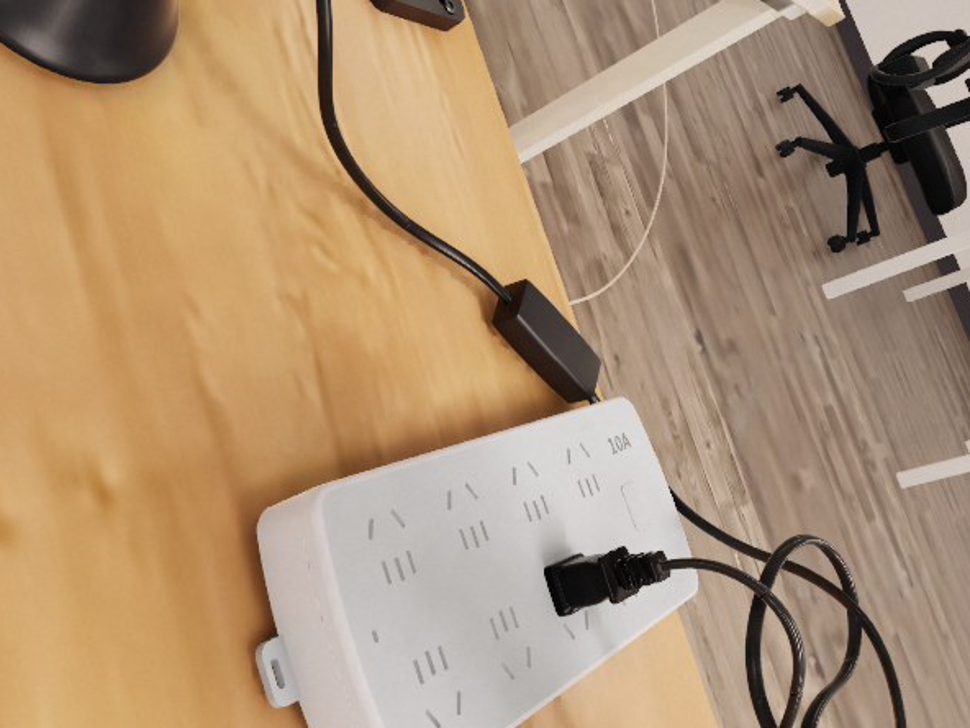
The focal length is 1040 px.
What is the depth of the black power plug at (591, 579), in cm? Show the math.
Actual span ≈ 4.2 cm
Edges: (549, 590), (660, 563)
Span in pixels = √((660 - 549)² + (590 - 563)²) = 114 px
Depth = focal length × actual span / span in pixels = 1040 × 4.2 / 114 = 38.3 cm
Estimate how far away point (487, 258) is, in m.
0.488
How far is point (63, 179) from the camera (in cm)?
31.9
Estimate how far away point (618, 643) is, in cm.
39.5
